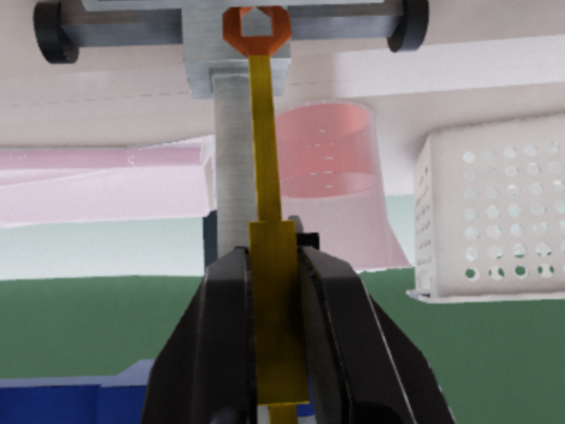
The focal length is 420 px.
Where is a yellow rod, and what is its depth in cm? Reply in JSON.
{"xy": [270, 248], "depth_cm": 9.7}
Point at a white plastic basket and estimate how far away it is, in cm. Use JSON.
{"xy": [442, 265], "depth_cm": 33.1}
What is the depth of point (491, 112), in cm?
32.7
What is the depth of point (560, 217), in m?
0.316
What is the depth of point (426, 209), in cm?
38.3
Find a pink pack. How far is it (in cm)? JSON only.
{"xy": [145, 185], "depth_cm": 42.2}
